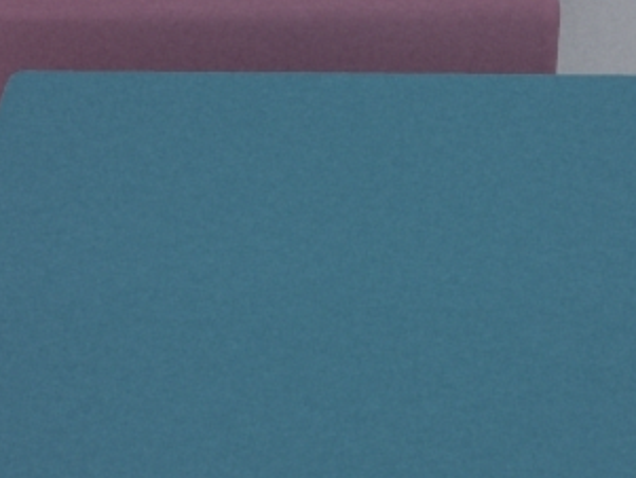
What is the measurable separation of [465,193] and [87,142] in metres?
0.031

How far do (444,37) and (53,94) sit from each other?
0.143 ft

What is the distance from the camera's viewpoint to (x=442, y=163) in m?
0.118

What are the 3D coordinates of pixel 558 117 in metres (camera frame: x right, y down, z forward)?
(0.020, -0.010, 0.122)

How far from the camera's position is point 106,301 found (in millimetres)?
106

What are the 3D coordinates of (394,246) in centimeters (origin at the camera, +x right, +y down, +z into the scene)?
(0.6, 0.1, 10.9)

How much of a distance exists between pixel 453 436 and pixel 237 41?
6.9 centimetres

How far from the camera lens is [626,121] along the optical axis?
0.399 feet

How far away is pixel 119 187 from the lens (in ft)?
0.381

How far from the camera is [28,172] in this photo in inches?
4.65

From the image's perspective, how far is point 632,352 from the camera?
10.0 centimetres

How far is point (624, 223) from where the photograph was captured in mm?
111

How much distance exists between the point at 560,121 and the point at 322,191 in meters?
0.022

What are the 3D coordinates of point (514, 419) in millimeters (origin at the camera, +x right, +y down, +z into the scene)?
(13, 12, 95)

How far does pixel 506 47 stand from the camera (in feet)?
0.497

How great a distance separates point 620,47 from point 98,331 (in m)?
0.137

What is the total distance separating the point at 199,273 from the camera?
10.8cm

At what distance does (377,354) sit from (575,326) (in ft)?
0.046
